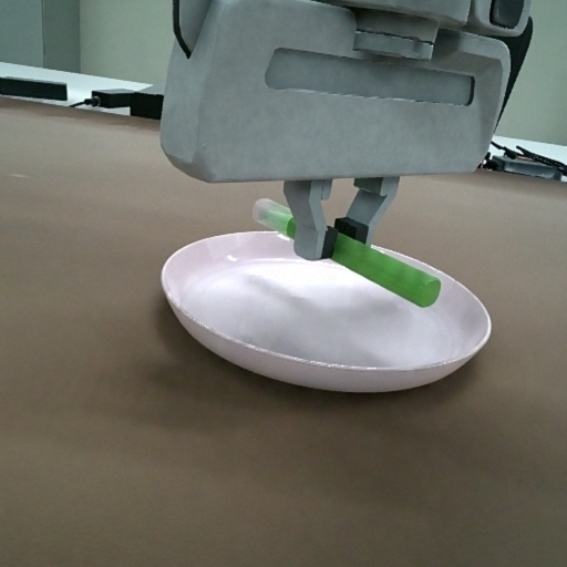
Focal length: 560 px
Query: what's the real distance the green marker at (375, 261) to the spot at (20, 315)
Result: 18.3 centimetres.
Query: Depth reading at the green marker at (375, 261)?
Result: 27.9 centimetres.
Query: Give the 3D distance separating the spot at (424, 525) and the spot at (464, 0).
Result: 21.3 centimetres.
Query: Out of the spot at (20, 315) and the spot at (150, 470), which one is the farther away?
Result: The spot at (20, 315).
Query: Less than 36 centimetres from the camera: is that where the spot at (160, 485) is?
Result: Yes.
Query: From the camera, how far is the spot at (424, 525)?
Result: 19.1 centimetres.
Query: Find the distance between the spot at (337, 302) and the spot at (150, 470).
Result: 17.3 centimetres.
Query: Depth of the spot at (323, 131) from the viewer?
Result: 25.2 centimetres.
